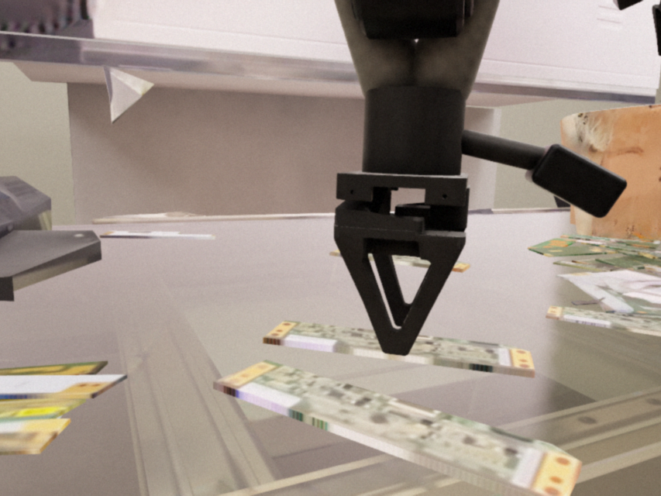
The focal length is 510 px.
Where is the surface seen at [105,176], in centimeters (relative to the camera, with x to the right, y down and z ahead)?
(-52.6, -16.7, 120.4)

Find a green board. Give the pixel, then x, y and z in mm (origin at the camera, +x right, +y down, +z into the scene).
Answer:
(431,348), at (60, 60, 306)

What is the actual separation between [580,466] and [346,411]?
94 mm

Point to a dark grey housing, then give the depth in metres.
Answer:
(15, 261), 0.461 metres

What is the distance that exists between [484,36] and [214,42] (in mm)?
593

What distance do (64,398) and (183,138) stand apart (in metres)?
1.108

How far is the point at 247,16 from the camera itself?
771 millimetres

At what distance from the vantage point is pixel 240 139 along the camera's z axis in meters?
1.318

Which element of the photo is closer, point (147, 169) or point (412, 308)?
point (412, 308)

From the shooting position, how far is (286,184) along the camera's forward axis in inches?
54.68

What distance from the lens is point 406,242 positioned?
0.266 meters

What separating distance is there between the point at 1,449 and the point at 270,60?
2.355 ft

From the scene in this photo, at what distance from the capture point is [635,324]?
370 mm

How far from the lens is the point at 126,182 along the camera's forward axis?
4.020ft

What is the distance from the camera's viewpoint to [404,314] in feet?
1.111

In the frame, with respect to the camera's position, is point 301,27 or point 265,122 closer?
point 301,27

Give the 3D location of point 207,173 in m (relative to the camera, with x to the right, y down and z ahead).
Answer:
(-0.310, -0.187, 1.299)

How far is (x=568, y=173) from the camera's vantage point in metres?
0.258

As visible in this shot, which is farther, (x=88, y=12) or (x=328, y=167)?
(x=328, y=167)
